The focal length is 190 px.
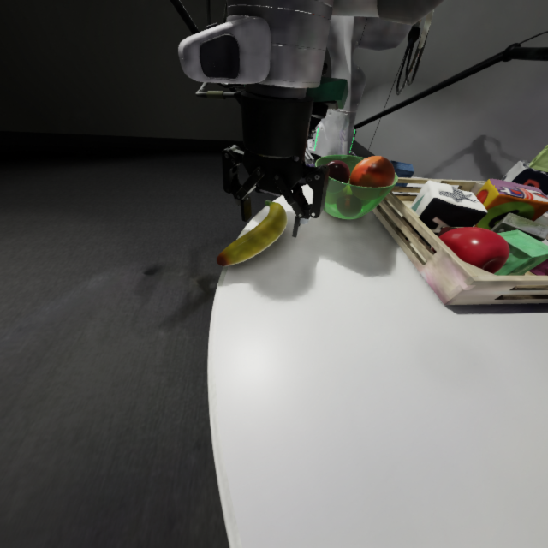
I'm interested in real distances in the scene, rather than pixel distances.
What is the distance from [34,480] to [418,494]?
1.506 metres

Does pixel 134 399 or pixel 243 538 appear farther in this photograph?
pixel 134 399

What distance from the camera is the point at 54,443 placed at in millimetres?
903

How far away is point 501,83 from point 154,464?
92.29 inches

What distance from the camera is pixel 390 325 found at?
0.782 feet

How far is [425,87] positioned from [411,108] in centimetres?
11.8

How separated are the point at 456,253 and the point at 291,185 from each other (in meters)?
0.239

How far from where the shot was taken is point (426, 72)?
1214mm

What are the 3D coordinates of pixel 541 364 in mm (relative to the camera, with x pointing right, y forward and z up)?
(303, 218, -102)

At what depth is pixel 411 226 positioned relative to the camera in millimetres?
330

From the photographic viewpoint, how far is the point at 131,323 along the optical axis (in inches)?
51.84

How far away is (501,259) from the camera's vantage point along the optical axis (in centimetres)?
24.6

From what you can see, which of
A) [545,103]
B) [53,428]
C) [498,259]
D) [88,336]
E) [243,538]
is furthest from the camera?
[88,336]

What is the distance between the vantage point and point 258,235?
0.934 ft

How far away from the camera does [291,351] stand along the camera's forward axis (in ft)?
0.687

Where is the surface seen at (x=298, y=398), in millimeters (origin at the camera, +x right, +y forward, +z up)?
(23, 181, -117)

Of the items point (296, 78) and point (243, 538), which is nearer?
point (243, 538)
